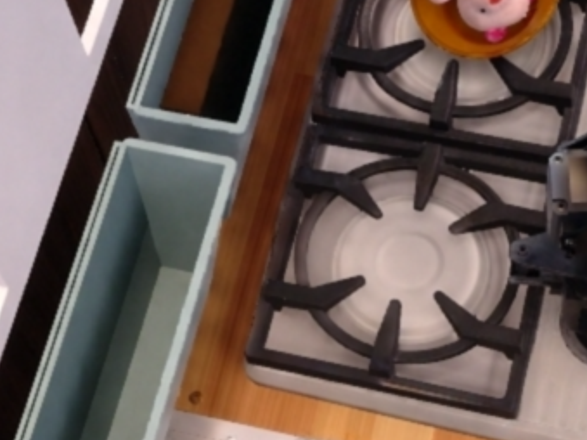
**Less than 1.3m from the camera: is that where the spot at pixel 316,407 is?
[A] Yes
[B] No**
A

**please estimate depth for the spot at pixel 47,350
[A] 3.04m
[B] 1.46m
[C] 0.70m
[D] 6.35m**
C

**Can you tell if the spot at pixel 158,137 is more than 0.6m away from the camera?
[A] Yes
[B] No**
A

**I want the one farther from the camera, the spot at pixel 187,314 or the spot at pixel 412,288.
[A] the spot at pixel 187,314
[B] the spot at pixel 412,288**
B

